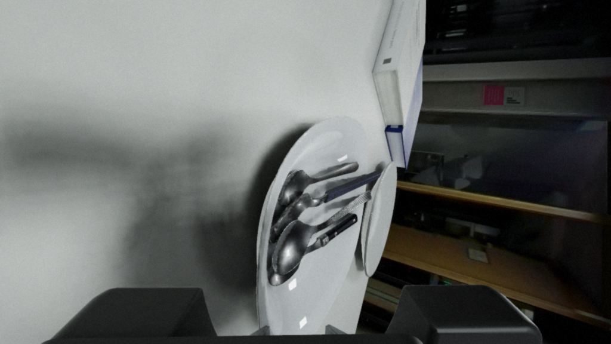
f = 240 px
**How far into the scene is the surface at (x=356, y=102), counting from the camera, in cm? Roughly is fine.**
34 centimeters

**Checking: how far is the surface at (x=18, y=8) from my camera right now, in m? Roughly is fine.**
0.07 meters

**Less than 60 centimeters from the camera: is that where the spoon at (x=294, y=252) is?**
yes

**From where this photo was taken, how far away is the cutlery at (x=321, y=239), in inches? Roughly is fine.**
10 inches

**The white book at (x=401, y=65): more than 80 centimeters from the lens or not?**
no

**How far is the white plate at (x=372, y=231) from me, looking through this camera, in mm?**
577 millimeters

